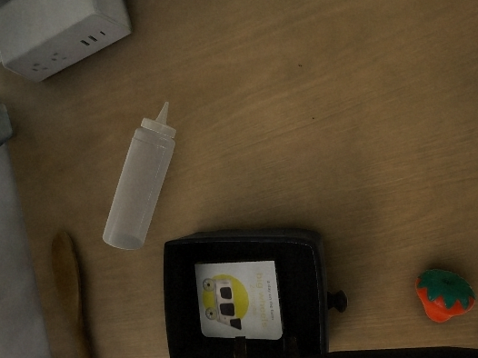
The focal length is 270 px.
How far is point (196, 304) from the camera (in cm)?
34.6
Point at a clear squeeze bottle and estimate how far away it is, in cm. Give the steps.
Pixel: (135, 224)
Edges: (119, 247), (157, 131)
Span in pixels = sqrt((157 - 119)**2 + (247 - 131)**2) = 122 px
Physical span ~ 14.9 cm
Distance = focal length * physical span / span in pixels = 270 * 14.9 / 122 = 33.0 cm
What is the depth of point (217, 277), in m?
0.320
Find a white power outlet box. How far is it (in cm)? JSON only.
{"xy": [47, 23], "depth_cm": 34.5}
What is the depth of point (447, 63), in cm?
26.9
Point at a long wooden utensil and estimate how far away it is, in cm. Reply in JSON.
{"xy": [63, 288], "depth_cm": 40.2}
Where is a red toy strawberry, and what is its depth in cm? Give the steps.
Pixel: (447, 286)
Edges: (422, 301), (466, 282)
Span in pixels = sqrt((466 - 422)**2 + (301 - 282)**2) = 48 px
Physical span ~ 4.2 cm
Distance = focal length * physical span / span in pixels = 270 * 4.2 / 48 = 23.6 cm
